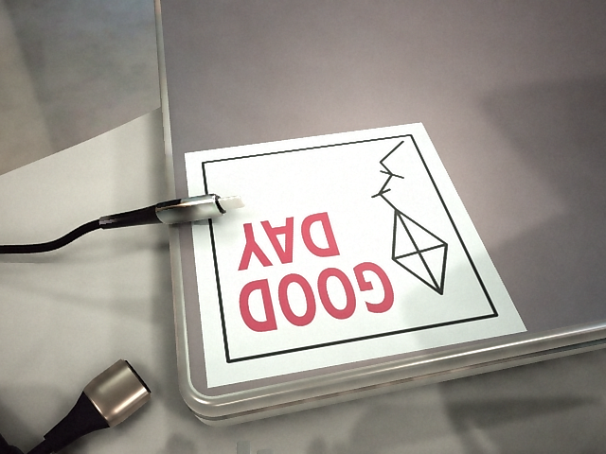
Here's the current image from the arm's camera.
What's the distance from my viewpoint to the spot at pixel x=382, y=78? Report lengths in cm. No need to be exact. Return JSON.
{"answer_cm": 21}
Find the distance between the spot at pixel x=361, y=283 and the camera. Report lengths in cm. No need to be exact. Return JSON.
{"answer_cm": 15}
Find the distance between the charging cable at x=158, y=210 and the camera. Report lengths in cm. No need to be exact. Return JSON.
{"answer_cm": 15}
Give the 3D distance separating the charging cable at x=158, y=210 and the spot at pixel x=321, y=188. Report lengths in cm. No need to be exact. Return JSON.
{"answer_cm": 6}
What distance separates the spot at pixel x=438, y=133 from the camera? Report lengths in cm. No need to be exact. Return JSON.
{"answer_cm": 19}
